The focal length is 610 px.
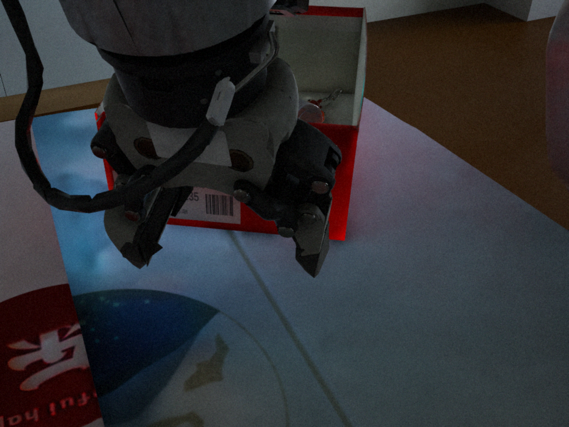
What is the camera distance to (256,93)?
0.229 metres

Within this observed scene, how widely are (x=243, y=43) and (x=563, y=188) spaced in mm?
1897

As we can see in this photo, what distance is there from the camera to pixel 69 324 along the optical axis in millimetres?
431

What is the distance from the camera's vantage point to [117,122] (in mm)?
244

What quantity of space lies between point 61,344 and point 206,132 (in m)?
0.287

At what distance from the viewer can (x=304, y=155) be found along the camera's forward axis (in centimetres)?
24.8

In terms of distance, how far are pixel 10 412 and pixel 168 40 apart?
0.287 m

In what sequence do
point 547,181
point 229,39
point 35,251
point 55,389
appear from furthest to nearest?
point 547,181 → point 35,251 → point 55,389 → point 229,39

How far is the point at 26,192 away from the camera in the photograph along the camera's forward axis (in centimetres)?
56.0

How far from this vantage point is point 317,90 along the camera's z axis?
72.0 cm

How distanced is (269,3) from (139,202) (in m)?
0.120

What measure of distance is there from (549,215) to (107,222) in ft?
5.605

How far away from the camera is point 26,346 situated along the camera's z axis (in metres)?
0.415

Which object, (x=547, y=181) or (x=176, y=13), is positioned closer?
(x=176, y=13)

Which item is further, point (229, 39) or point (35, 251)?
point (35, 251)

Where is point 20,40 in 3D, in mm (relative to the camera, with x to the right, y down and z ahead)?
(-102, -67, 236)

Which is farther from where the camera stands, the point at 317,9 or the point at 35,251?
the point at 317,9

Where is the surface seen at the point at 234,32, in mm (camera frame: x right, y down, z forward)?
(-15, -56, 188)

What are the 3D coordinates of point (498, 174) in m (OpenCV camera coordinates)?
(0.682, -0.123, 1.939)

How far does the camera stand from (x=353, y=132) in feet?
1.464

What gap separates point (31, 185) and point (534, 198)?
5.283 ft

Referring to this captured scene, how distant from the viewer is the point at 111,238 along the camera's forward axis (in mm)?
299

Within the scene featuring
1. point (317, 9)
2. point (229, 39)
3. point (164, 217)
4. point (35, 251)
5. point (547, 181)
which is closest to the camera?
point (229, 39)
